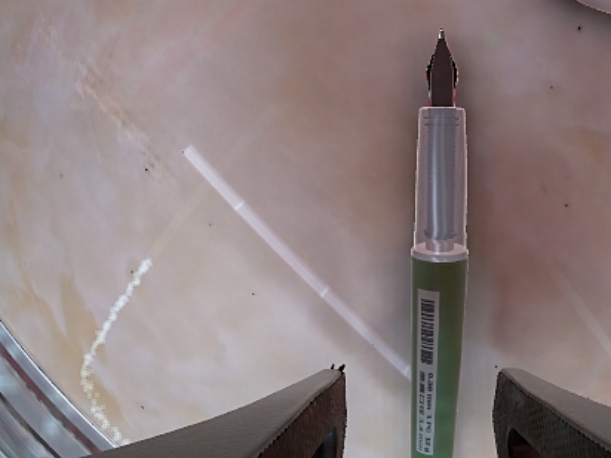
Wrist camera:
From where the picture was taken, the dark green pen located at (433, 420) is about 8.5 centimeters away.
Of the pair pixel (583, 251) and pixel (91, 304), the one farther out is pixel (91, 304).
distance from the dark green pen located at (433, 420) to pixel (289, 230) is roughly 5.4 centimeters
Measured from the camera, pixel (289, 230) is 9.5 centimeters away.
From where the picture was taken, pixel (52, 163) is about 10.8 centimeters away.
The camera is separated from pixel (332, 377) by 7.3 centimeters.
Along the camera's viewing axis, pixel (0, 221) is 11.8 centimeters out.
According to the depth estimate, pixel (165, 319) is 10.9 centimeters from the camera.
